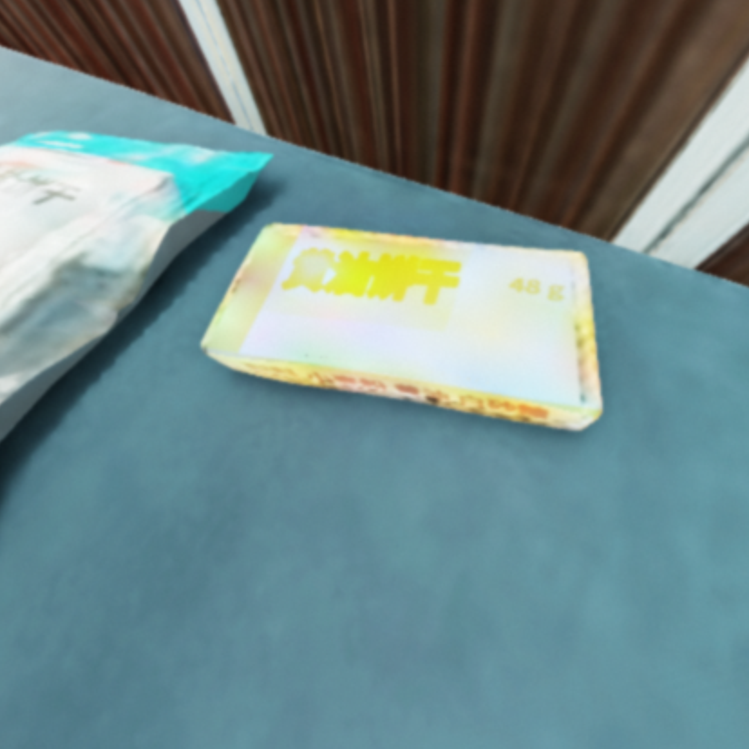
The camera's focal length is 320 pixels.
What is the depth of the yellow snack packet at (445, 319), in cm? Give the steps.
Actual size ≈ 14.7 cm
Edge pixels: (231, 283), (594, 344)
Size in pixels = √((594 − 231)² + (344 − 283)²) = 368 px
Depth = focal length × actual size / size in pixels = 320 × 14.7 / 368 = 12.8 cm
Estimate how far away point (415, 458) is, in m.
0.119
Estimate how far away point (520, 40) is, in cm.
17.9
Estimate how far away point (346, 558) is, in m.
0.106
